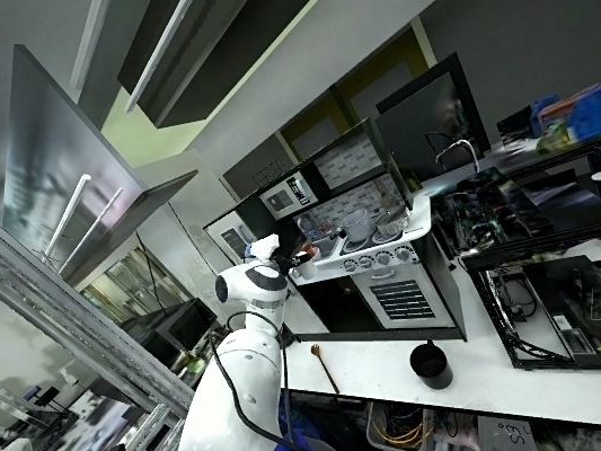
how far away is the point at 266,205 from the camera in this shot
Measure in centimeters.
About 112.7cm.
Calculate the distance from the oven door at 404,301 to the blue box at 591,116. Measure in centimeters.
About 82.6cm.
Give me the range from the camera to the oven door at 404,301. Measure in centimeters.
About 90.0cm.
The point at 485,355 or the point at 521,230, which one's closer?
The point at 521,230.
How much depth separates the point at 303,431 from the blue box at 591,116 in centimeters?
About 38.6cm.
